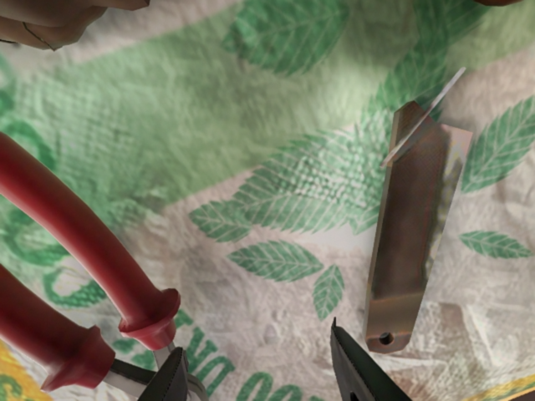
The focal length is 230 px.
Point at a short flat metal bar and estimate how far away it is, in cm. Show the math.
Location: (411, 179)
Opposite edges: (368, 350), (437, 122)
Span in the image = √((437 − 368)² + (350 − 122)²) = 238 px
True span ≈ 13.0 cm
Depth = focal length × true span / span in the image = 230 × 13.0 / 238 = 12.6 cm
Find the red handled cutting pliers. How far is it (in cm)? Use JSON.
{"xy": [138, 314], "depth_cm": 10.6}
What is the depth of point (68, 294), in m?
0.124
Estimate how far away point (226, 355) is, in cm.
14.3
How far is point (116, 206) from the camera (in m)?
0.118
